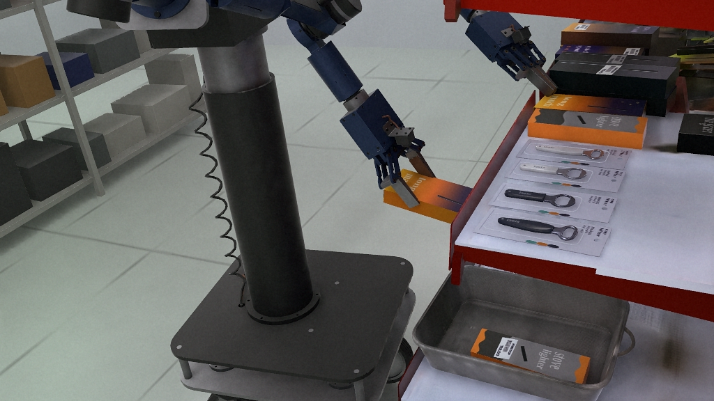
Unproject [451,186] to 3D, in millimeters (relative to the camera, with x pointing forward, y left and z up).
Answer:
(1119, -158, 23)

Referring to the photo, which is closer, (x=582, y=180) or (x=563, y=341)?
(x=582, y=180)

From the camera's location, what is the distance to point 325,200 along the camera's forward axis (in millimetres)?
3011

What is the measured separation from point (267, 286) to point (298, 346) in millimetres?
162

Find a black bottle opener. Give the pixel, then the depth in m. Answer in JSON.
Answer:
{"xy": [544, 205], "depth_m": 0.913}

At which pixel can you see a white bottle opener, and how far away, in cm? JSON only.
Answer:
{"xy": [607, 160], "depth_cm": 100.8}

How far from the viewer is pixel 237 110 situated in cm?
139.5

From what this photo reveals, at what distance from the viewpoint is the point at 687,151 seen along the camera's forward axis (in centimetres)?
100.1

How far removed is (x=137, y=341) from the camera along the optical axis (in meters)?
2.272

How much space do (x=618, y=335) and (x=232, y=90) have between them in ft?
2.845

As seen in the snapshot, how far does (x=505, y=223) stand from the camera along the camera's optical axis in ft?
2.874

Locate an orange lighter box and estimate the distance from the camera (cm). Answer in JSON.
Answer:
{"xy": [576, 131], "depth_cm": 106.9}

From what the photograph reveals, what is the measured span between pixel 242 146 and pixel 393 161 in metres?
0.475

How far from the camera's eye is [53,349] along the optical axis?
2286mm

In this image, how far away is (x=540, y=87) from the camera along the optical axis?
119.3cm

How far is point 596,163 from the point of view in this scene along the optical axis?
3.294 feet

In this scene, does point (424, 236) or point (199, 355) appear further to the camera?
point (424, 236)

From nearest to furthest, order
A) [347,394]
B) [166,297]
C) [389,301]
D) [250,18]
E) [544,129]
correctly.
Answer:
[544,129] < [250,18] < [347,394] < [389,301] < [166,297]

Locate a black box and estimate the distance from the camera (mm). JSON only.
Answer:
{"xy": [631, 85], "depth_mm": 1131}

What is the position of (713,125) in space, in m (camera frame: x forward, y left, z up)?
(1.002, -0.535, 0.112)

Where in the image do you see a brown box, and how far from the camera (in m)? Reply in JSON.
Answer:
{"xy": [608, 37], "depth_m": 1.293}

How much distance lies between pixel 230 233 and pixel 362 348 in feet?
4.697
